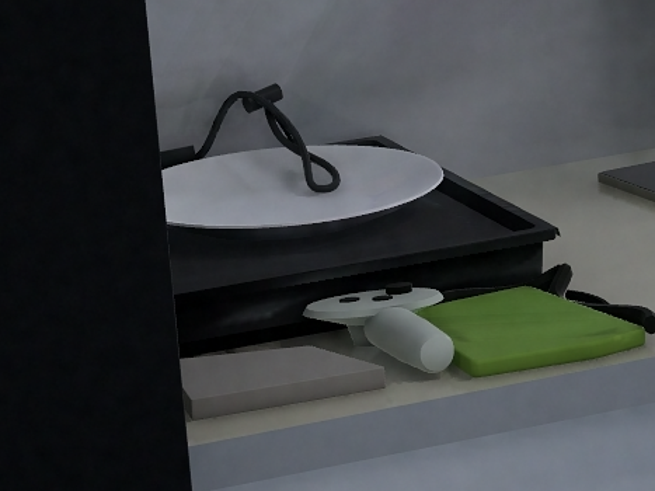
A string stretched from the spot at pixel (356, 163) to the spot at pixel (425, 314) would measure 0.33 metres.
Between the black looped cord at (183, 155) and the grey notebook at (312, 365), the greater distance from the camera belongs to the black looped cord.
From where the picture was taken, the spot at pixel (98, 79) is about 2.14 metres away.
The depth gap between the spot at pixel (37, 404) and the farther spot at pixel (356, 163) is 0.62 metres.
The distance from the camera to the spot at pixel (142, 371) is 2.20 metres.
